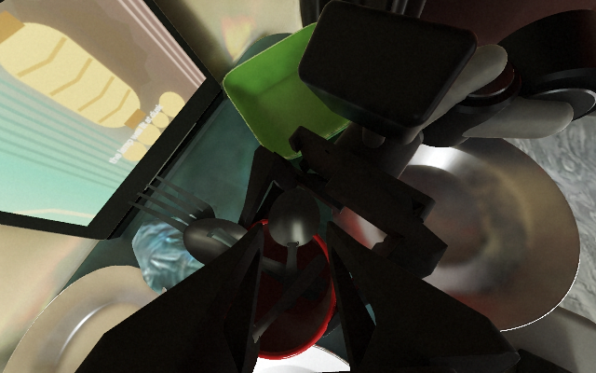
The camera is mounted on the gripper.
<question>Which is at less depth: point (439, 130) or the metal fork at (182, 215)?</question>
<answer>the metal fork at (182, 215)</answer>
<question>Which is at less depth: point (381, 352) or the metal spoon at (302, 282)?</question>
<answer>point (381, 352)</answer>
<question>Which is at less depth: point (414, 8) or point (148, 174)?</question>
<answer>point (148, 174)</answer>
<question>Which is at less depth: point (115, 180) or point (349, 358)?</question>
<answer>point (349, 358)</answer>
<question>Roughly how far is the metal fork at (182, 215) from the metal spoon at (302, 282) in the actual scene, in inches? No need to be exact.</question>
<answer>4 inches</answer>
<question>Please determine how far apart point (349, 358) and point (148, 174) are. (Unit: inches) No need to be exact.</question>
<answer>12 inches</answer>
<question>Tell me the distance from the viewpoint to point (471, 296). (Unit: inches) No need to be exact.</question>
<answer>6 inches</answer>
